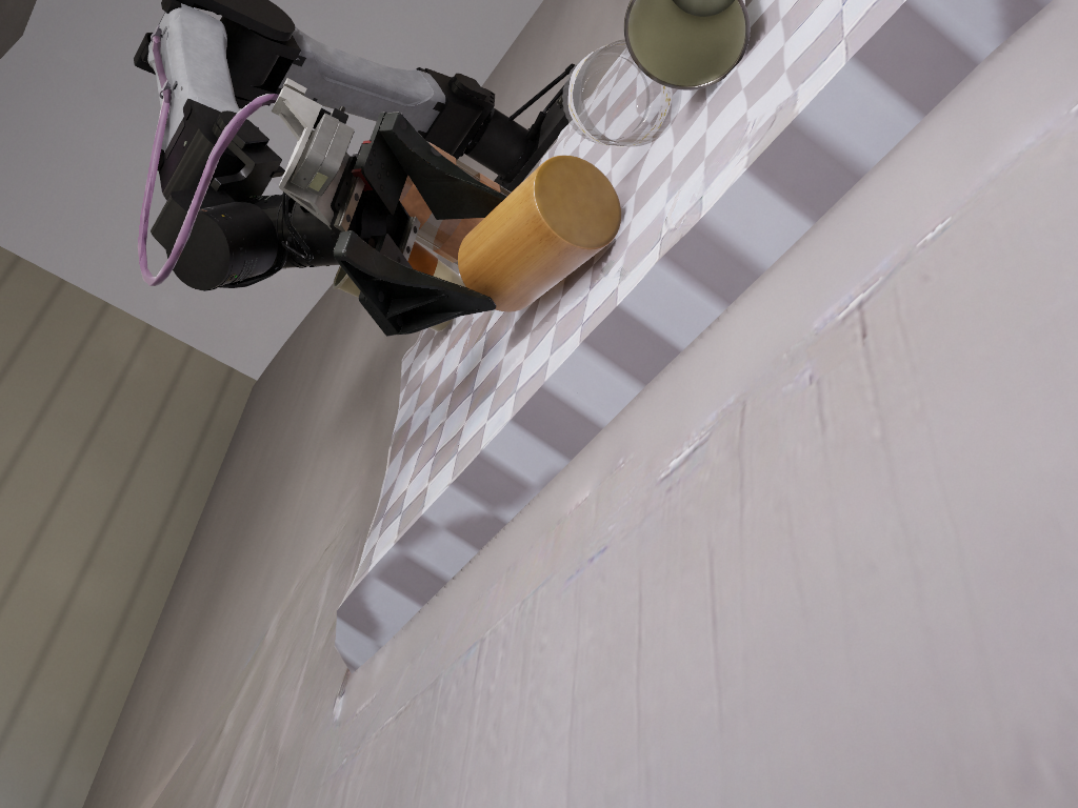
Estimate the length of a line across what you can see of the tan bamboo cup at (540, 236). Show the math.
Physical span ≈ 7.0 cm
Endpoints: (504, 198), (573, 271)
Apparent span = √((573 − 504)² + (271 − 198)²) = 100 px
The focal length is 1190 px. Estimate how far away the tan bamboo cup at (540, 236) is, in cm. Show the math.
Distance = focal length × physical span ÷ apparent span = 1190 × 7.0 ÷ 100 = 83.3 cm
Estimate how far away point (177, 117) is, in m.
0.96
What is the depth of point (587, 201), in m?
0.82
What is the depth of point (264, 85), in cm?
115.6
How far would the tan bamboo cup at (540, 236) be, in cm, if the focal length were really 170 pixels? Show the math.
Distance = focal length × physical span ÷ apparent span = 170 × 7.0 ÷ 100 = 11.9 cm
